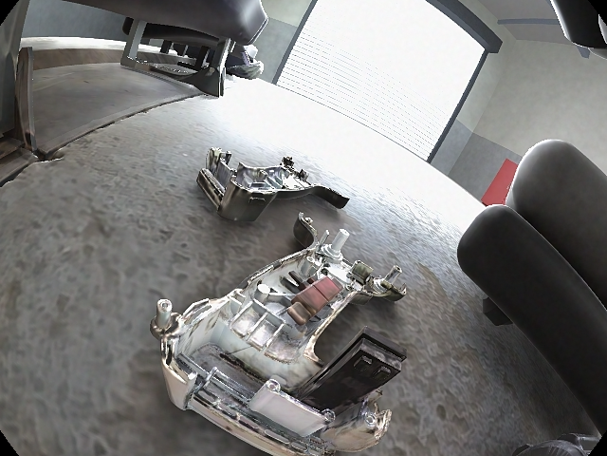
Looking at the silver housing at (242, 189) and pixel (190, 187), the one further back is pixel (190, 187).
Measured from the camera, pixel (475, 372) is 15 cm away.
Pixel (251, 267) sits 15 cm from the camera.
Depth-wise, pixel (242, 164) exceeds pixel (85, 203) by 8 cm.
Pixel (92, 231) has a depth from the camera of 11 cm.
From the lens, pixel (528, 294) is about 13 cm away.
